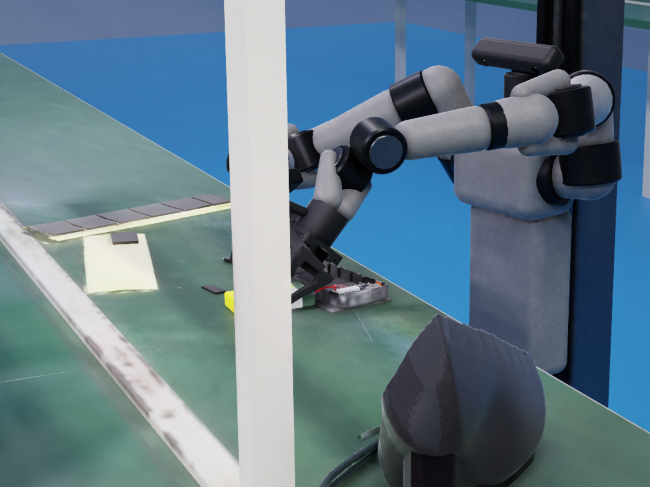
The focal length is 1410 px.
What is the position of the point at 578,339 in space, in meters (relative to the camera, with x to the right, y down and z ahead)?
(0.437, 0.166, 2.426)

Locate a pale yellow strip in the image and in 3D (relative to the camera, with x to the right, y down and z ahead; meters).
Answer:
(168, 214), at (-0.260, -0.048, 2.337)

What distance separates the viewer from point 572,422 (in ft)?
4.783

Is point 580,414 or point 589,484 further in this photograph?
point 580,414

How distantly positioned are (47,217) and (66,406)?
0.857 m

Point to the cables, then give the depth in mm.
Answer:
(329, 475), 1289 mm

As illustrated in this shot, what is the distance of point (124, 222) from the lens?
2284 millimetres

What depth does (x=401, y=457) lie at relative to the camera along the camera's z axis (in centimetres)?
120.9

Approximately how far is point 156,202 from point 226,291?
0.566 metres

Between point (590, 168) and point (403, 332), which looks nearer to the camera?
point (403, 332)

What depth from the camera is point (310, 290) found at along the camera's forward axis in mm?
1818

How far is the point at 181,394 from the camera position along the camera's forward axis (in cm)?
155.3

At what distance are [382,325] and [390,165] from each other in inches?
8.49

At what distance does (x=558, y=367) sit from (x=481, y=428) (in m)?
1.153

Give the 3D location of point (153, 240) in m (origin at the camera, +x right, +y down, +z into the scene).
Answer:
(-0.269, -0.004, 2.202)

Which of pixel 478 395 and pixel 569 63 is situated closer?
pixel 478 395

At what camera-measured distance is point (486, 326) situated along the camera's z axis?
2396 millimetres

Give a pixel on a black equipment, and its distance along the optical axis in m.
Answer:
(476,420), 1.210 m

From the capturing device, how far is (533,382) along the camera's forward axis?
138.7 cm

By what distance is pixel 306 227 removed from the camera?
1.832 m
